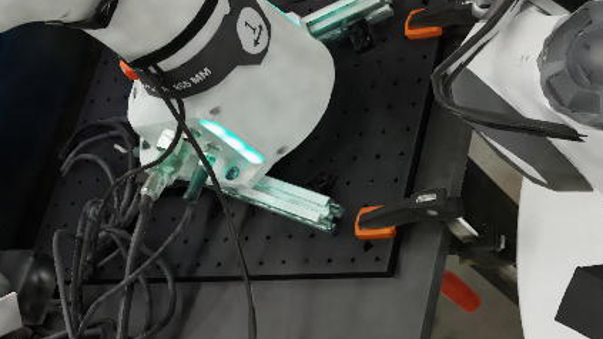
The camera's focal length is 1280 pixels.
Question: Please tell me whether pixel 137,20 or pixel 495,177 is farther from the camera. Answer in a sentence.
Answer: Pixel 495,177 is further away.

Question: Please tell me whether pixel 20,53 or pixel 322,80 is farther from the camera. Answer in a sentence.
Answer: Pixel 20,53 is further away.

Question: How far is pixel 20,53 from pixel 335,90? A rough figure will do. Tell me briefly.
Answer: Close to 0.4m.

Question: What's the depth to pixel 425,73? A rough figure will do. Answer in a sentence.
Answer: It's 1.2m away.

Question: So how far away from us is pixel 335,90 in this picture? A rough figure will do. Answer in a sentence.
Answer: Its depth is about 1.2m.

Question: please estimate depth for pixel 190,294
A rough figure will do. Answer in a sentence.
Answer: I'd say 1.2m.

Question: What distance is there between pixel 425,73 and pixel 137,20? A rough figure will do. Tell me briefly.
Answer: ~0.3m

